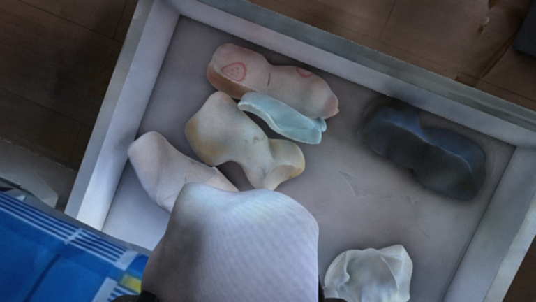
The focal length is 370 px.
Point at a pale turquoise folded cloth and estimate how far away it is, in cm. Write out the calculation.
Pixel: (278, 118)
Edges: (240, 101), (320, 134)
Span in pixels = √((320 − 240)² + (134 − 101)²) = 87 px
True span ≈ 9.2 cm
Depth = focal length × true span / span in pixels = 370 × 9.2 / 87 = 39.1 cm
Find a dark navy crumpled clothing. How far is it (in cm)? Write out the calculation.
Pixel: (453, 162)
Edges: (363, 114), (483, 183)
Span in pixels = √((483 − 363)² + (183 − 114)²) = 138 px
True span ≈ 14.9 cm
Depth = focal length × true span / span in pixels = 370 × 14.9 / 138 = 39.9 cm
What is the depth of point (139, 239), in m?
0.48
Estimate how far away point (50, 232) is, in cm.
24.3
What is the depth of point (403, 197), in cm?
43.8
